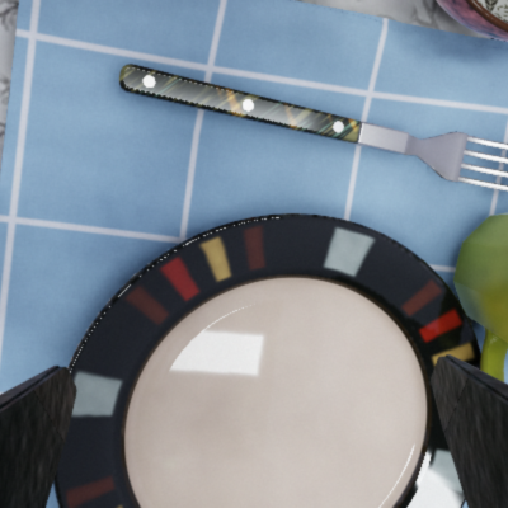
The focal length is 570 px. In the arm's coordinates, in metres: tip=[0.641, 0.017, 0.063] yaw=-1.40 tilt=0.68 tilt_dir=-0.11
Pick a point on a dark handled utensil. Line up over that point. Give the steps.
Dark handled utensil: pixel (189, 94)
Spot straight below the gripper: (191, 265)
Offset right in the image ~ 0.003 m
Offset up in the image ~ 0.078 m
Image right, in the arm's axes = (cos(yaw), sin(yaw)) = (cos(-1.40), sin(-1.40)) = (0.170, -0.985)
Image up, in the arm's axes = (-sin(yaw), cos(yaw)) = (0.985, 0.170)
Move = offset right * image right + offset up * image up = 0.003 * (0.170, -0.985) + 0.078 * (0.985, 0.170) = (0.077, 0.010) m
New position = tip + move = (0.641, 0.017) + (0.077, 0.010) = (0.718, 0.027) m
Distance to move = sqrt(0.077**2 + 0.010**2) = 0.078 m
Already lined up (within 0.02 m)? 0.078 >= 0.02, so no
